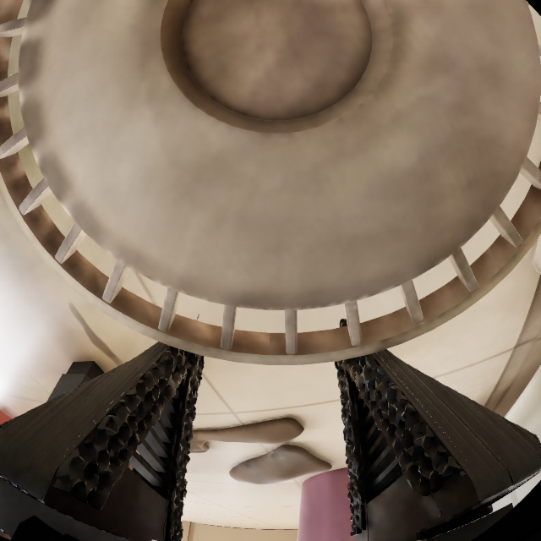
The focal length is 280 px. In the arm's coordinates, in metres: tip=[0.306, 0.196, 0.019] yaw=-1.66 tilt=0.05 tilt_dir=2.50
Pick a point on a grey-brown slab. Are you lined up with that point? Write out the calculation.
Grey-brown slab: at (292, 463)
Going straight down, the gripper lands at: (274, 250)
Error right in the image ≈ 0.025 m
Error up in the image ≈ -0.299 m
Image right, in the arm's axes = (cos(yaw), sin(yaw)) = (cos(-1.66), sin(-1.66)) = (-0.089, -0.996)
Image up, in the arm's axes = (-sin(yaw), cos(yaw)) = (0.996, -0.089)
Move = error right · image right + error up · image up = 0.025 · (-0.089, -0.996) + (-0.299) · (0.996, -0.089) = (-0.300, 0.002) m
Goal = tip + move = (0.306, 0.196) + (-0.300, 0.002) = (0.006, 0.198) m
Length of the move = √((-0.300)² + 0.002²) = 0.300 m
Lined up (within 0.02 m)? 0.300 ≥ 0.02, so no
